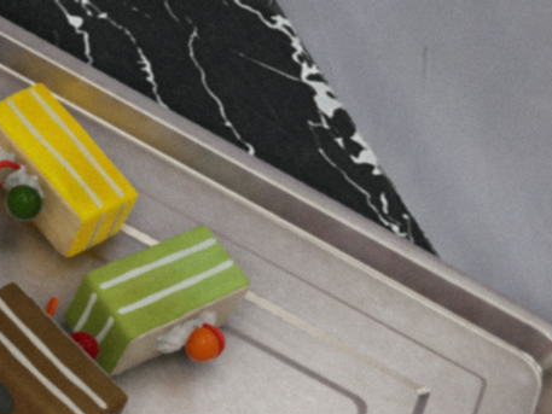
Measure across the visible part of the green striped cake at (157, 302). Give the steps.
Real size ≈ 4.1 cm
Opposite edges: (137, 252), (177, 349)
Size in pixels = √((177 - 137)² + (349 - 252)²) = 105 px
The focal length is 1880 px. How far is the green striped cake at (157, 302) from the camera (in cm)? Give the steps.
Depth = focal length × real size / size in pixels = 1880 × 4.1 / 105 = 73.4 cm
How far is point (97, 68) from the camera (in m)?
0.826
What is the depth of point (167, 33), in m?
0.856
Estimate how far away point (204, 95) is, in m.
0.842
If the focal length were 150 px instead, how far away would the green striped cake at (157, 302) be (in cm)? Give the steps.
Depth = focal length × real size / size in pixels = 150 × 4.1 / 105 = 5.9 cm
